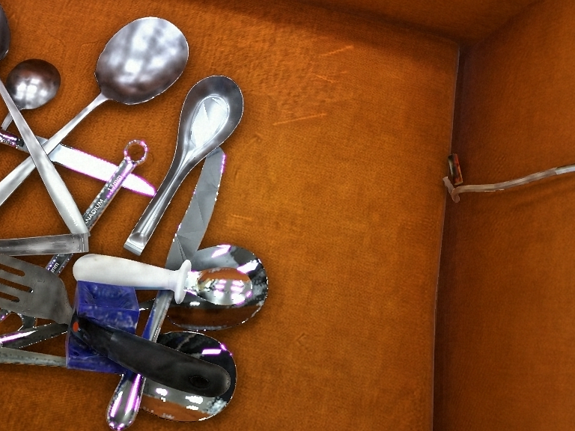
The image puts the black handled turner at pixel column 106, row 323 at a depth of 0.521 m.
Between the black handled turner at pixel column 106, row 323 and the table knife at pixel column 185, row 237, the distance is 0.097 m.
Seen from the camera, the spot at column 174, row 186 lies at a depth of 0.608 m.
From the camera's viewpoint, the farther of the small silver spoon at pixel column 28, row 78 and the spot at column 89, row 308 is the small silver spoon at pixel column 28, row 78.
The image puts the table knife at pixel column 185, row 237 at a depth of 0.589 m.
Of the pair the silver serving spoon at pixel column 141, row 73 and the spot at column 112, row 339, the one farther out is the silver serving spoon at pixel column 141, row 73.
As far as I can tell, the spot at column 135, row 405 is 0.537 m from the camera.
